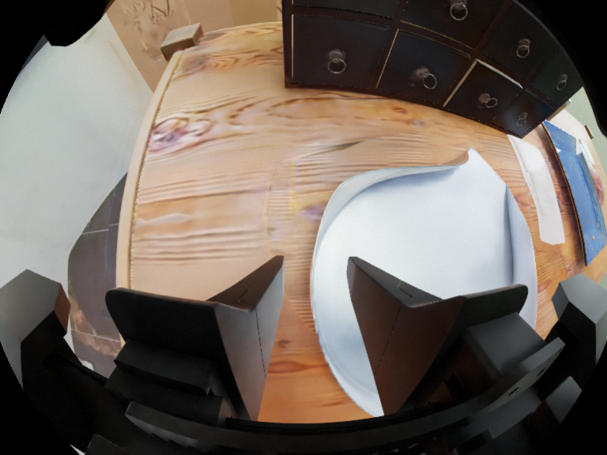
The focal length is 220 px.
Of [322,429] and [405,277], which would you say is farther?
[405,277]

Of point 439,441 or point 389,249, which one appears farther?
point 389,249

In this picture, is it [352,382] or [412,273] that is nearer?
[352,382]

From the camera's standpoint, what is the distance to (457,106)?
20.9 cm

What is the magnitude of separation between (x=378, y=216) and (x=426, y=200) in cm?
5.8

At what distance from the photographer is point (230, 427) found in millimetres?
31

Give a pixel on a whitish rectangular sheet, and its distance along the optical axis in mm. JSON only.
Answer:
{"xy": [536, 159], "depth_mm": 219}

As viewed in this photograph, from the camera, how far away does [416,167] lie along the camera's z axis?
15.9 cm

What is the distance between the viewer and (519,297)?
1.39 inches

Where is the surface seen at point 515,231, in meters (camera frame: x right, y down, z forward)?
(0.248, 0.004, 0.177)

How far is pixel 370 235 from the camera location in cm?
18.5

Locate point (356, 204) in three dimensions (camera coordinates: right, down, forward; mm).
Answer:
(46, -20, 191)

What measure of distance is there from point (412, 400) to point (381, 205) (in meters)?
0.165

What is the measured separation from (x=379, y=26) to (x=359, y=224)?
0.616ft

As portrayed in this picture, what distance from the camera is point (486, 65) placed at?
13.8cm

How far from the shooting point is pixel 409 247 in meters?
0.183

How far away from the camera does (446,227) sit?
7.43 inches

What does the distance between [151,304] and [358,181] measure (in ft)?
0.494
